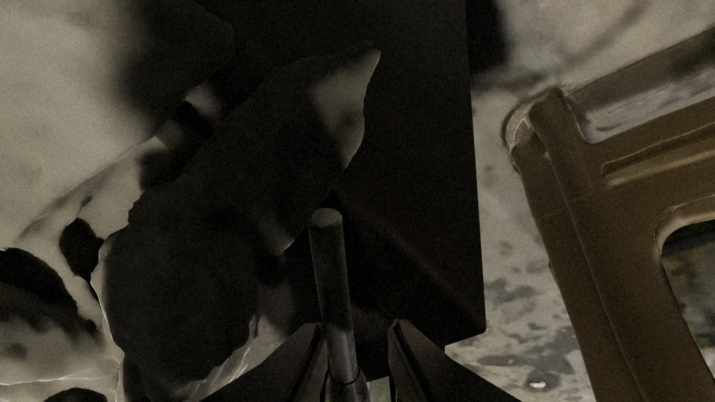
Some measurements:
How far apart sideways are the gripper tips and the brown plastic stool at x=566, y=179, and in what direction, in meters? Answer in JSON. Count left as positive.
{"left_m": -0.153}
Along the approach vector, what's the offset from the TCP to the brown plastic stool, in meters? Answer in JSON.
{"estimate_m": 0.222}
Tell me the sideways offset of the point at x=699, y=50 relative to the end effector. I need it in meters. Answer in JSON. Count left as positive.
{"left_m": -0.276}
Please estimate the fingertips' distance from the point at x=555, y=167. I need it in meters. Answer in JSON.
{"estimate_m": 0.289}
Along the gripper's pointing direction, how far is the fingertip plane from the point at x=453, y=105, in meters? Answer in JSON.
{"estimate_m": 0.102}
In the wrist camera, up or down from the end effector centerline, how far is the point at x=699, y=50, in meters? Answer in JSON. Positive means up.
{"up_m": 0.069}
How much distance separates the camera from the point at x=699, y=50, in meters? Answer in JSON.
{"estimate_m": 0.374}
